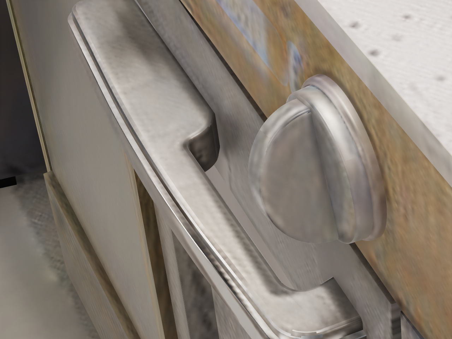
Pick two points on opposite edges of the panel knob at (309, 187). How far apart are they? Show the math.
Physical span ≈ 4.8 cm
Edge pixels: (282, 105), (328, 241)
Span in the image = sqrt((328 - 282)^2 + (241 - 105)^2) = 144 px
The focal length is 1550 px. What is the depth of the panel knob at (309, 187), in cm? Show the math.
Depth = focal length * physical span / span in the image = 1550 * 4.8 / 144 = 51.7 cm
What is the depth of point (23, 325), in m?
1.226
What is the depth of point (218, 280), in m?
0.576
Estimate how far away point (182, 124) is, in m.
0.629
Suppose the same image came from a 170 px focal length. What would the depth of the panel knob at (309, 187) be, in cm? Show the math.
Depth = focal length * physical span / span in the image = 170 * 4.8 / 144 = 5.7 cm
